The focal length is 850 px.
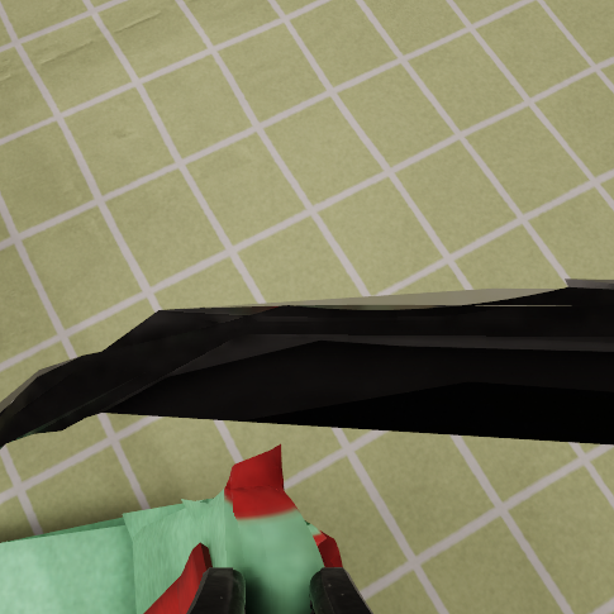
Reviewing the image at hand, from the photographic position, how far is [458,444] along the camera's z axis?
33.7cm

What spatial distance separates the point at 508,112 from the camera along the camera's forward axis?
1.278ft

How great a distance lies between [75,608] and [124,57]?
237mm

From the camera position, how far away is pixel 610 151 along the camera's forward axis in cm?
38.6

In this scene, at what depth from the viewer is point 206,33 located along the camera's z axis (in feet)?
1.29

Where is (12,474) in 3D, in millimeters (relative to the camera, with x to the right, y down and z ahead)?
(-111, 63, 319)

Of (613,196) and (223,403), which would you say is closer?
(223,403)

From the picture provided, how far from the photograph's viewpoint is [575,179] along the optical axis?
0.38m

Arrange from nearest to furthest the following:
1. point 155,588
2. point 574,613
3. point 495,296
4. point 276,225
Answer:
1. point 495,296
2. point 155,588
3. point 574,613
4. point 276,225

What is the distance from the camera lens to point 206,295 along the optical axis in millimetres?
349

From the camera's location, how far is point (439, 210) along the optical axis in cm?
37.0

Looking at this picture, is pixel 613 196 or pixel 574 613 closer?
pixel 574 613

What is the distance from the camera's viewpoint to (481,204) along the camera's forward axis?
0.37 metres

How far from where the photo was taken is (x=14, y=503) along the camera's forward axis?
0.32 metres

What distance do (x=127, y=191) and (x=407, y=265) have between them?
124 millimetres

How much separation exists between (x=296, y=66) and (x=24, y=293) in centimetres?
16.1

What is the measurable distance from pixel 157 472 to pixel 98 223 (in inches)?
4.25

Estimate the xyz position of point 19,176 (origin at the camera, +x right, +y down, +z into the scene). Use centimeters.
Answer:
(-12.5, -5.7, 36.1)

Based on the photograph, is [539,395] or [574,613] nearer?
[539,395]

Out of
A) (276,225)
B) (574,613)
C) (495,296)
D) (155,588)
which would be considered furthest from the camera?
(276,225)

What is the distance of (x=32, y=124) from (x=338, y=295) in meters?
0.16

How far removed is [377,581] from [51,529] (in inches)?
4.74

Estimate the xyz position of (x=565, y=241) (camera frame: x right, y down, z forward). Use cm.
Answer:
(10.9, -2.8, 37.0)
